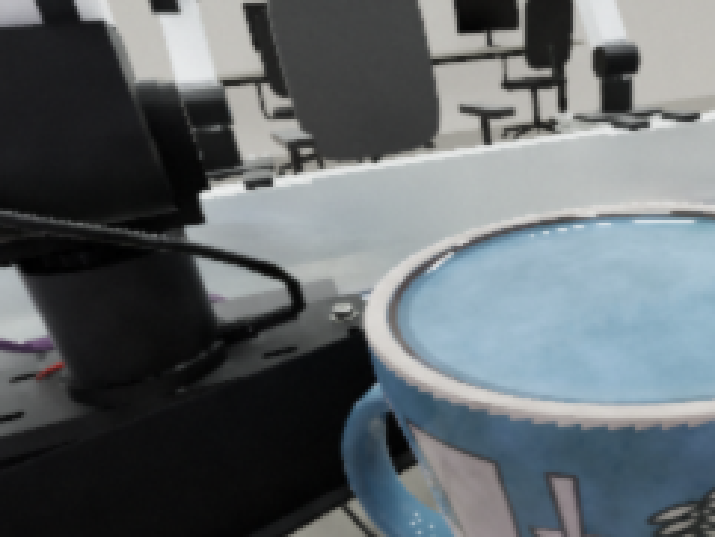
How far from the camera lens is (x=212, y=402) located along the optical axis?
177 mm

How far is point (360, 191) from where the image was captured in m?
0.71

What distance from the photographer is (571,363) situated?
84mm

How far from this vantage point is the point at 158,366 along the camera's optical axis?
29.9 centimetres

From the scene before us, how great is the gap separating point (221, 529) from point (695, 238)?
149 millimetres

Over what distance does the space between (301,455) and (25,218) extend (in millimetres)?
120

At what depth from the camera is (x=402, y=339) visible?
0.10 meters

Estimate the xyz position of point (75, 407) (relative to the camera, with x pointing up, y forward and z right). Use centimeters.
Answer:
(-6.3, 30.5, -10.8)

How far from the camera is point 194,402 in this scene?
17.5 cm

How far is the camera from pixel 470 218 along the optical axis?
0.55 metres

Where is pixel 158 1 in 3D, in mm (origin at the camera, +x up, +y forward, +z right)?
(277, 804, -183)

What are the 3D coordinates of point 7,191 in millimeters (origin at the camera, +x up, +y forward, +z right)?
(21, 253, -104)

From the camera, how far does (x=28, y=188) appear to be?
0.832ft

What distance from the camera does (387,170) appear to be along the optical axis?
0.80m
